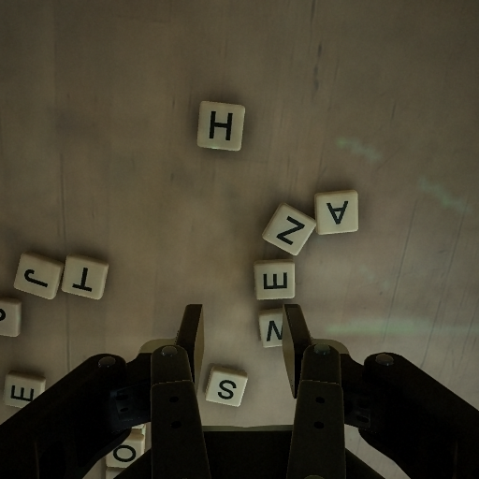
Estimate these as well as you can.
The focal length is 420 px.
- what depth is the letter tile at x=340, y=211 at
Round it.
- 0.19 m
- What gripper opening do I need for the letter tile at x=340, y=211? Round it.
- 0.02 m
